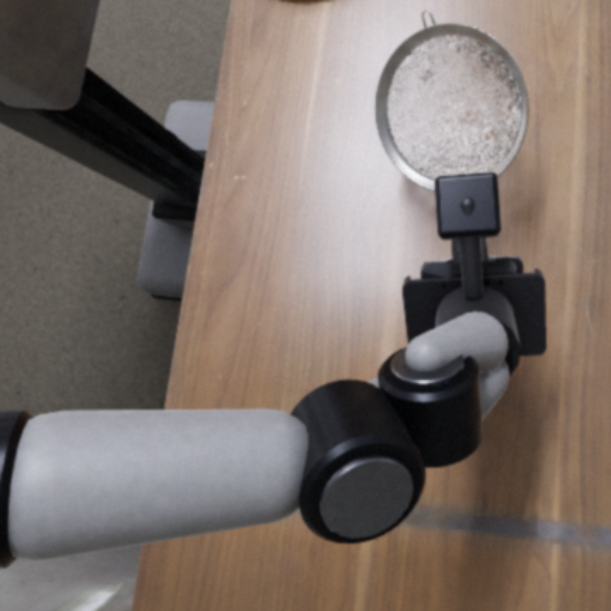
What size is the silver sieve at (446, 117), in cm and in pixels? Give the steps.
True span ≈ 14.2 cm
Edges: (414, 182), (488, 34)
Span in pixels = sqrt((488 - 414)^2 + (182 - 34)^2) = 165 px
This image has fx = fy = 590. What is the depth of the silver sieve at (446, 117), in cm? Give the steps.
Distance from the camera = focal length * true span / span in pixels = 590 * 14.2 / 165 = 50.8 cm
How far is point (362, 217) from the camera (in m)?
0.616
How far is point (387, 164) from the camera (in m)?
0.624
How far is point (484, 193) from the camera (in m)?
0.392
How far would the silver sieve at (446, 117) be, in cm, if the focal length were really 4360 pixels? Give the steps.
Distance from the camera = focal length * true span / span in pixels = 4360 * 14.2 / 165 = 375.2 cm
